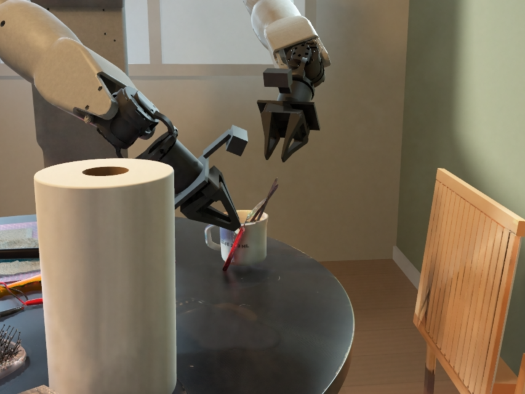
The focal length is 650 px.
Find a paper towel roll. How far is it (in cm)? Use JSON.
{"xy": [95, 309], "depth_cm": 57.4}
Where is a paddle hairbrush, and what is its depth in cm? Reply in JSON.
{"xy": [8, 354], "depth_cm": 69.9}
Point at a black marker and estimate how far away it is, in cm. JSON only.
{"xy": [15, 255], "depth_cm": 99.0}
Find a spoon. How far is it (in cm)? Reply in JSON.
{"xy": [257, 207], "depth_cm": 94.1}
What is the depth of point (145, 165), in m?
0.632
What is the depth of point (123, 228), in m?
0.562
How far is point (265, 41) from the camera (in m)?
1.336
